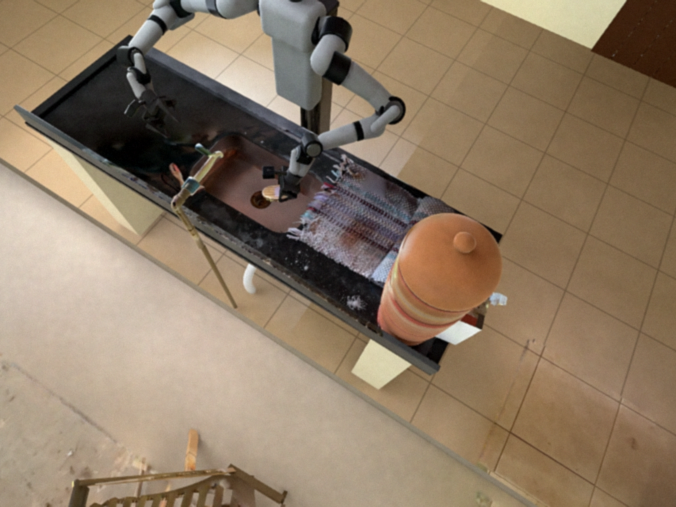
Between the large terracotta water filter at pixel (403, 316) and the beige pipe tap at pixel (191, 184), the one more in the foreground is the large terracotta water filter.
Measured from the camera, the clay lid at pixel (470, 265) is 0.88 m away.
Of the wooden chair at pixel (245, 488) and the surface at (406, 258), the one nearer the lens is the surface at (406, 258).
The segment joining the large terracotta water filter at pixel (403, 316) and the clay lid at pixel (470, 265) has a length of 0.26 m.
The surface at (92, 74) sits 1.74 m from the camera.
